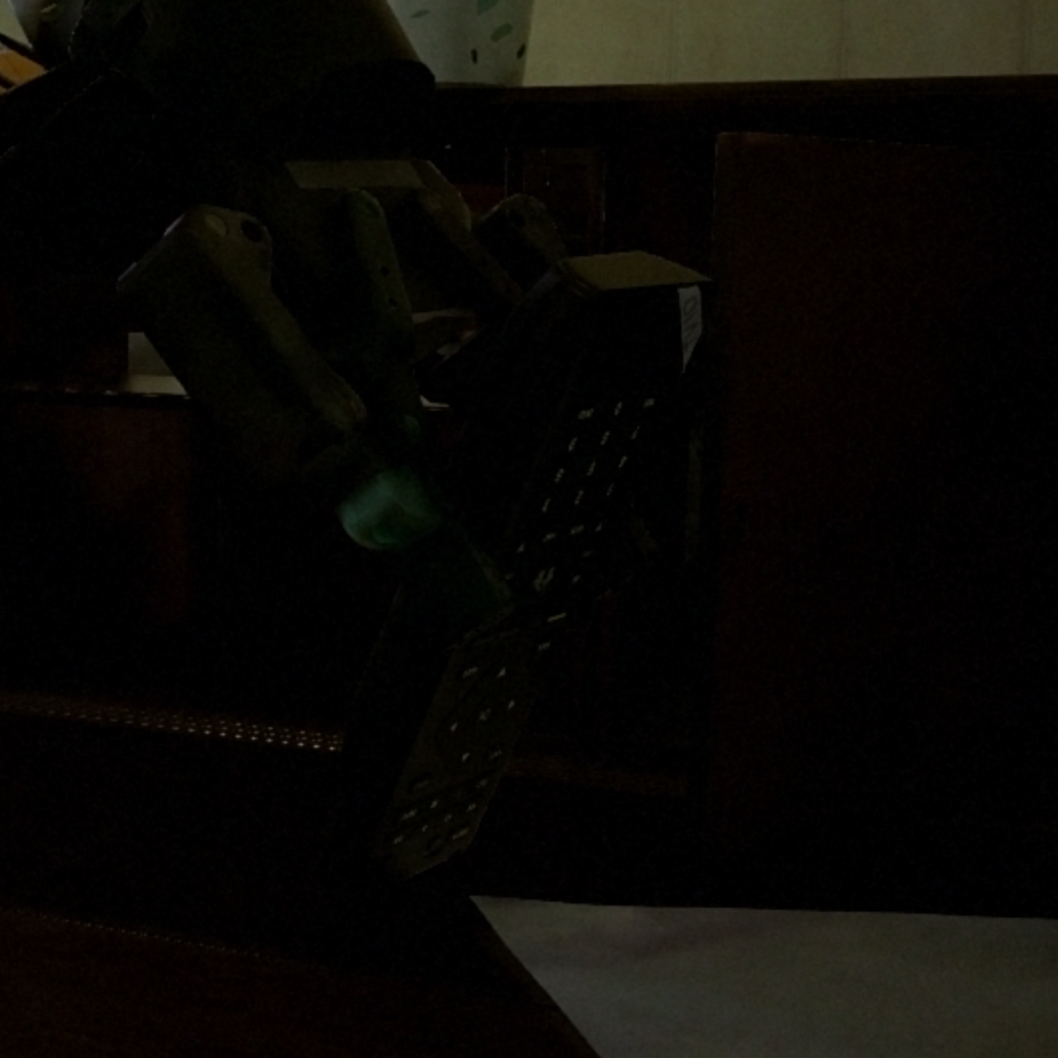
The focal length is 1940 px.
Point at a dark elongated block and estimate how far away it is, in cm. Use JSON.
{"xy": [413, 728], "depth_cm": 43.4}
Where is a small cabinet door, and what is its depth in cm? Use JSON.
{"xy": [932, 391], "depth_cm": 62.0}
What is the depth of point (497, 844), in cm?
63.4
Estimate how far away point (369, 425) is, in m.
0.415
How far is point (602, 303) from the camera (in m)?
0.393
